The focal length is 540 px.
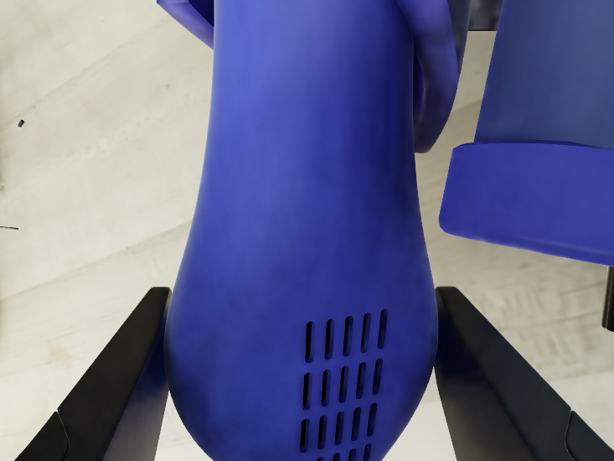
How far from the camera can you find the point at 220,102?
3.36 inches

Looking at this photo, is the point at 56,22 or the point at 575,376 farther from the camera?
the point at 56,22

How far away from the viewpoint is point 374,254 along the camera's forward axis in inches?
3.46

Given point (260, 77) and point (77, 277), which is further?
point (77, 277)

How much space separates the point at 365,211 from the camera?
85 mm

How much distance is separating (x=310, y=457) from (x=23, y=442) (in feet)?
0.81

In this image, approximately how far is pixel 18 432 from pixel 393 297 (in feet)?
0.89

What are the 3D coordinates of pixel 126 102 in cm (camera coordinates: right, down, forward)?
(-8.5, -6.0, 24.9)

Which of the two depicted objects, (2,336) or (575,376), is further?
(2,336)

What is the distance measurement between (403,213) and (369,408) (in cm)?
3.7

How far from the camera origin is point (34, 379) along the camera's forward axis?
0.27m

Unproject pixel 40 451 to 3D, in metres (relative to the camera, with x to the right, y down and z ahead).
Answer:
(-0.039, 0.032, 0.076)

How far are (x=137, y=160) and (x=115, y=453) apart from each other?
18.4 cm

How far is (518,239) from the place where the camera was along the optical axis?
0.156 ft

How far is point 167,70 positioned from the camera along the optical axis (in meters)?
0.24

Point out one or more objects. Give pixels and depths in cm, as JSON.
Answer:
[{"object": "blue hot air gun", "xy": [269, 365], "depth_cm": 8.9}]

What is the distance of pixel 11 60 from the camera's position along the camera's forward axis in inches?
11.21

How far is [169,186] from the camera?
23.7 centimetres
